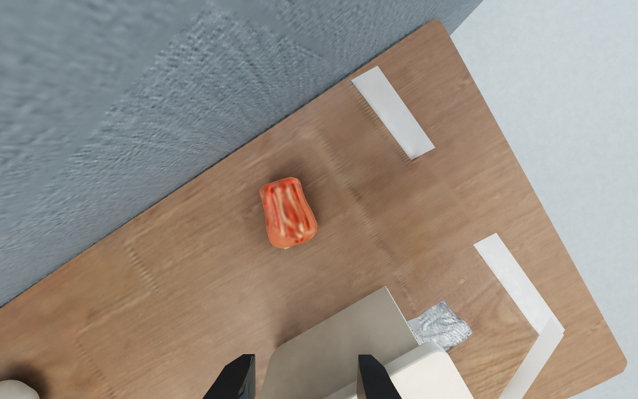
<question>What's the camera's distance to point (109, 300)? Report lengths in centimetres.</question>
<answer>24.1 cm</answer>
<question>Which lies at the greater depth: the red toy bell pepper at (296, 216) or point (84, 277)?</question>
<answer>point (84, 277)</answer>
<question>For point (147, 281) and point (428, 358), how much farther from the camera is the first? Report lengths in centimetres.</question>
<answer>10.3 cm</answer>
